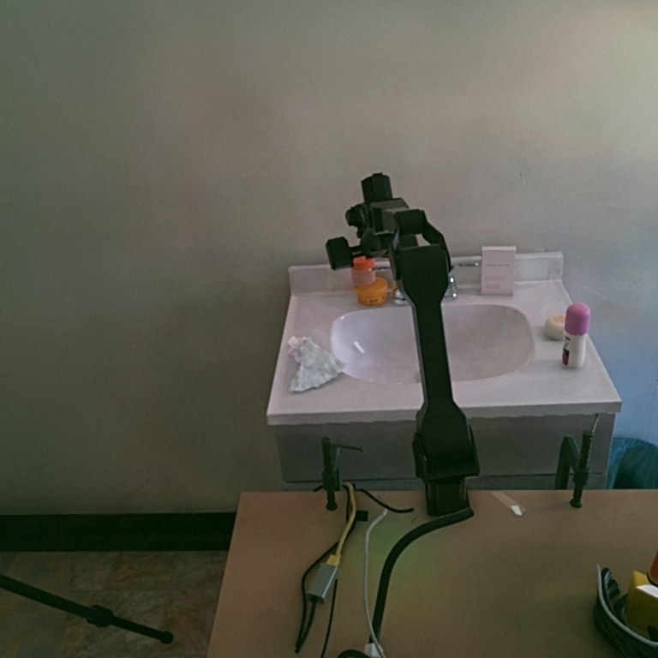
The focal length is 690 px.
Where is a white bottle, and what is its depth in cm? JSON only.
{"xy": [576, 361], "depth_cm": 125.6}
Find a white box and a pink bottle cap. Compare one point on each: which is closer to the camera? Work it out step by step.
White box: pixel (498, 277), depth ≈ 150.6 cm
Pink bottle cap: pixel (578, 320), depth ≈ 121.1 cm
Compare the depths: 121.1 < 150.6
Answer: pink bottle cap
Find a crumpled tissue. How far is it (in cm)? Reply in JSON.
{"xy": [308, 373], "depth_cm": 129.7}
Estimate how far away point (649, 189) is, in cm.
146.2
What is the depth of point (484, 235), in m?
1.54
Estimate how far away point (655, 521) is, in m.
1.02
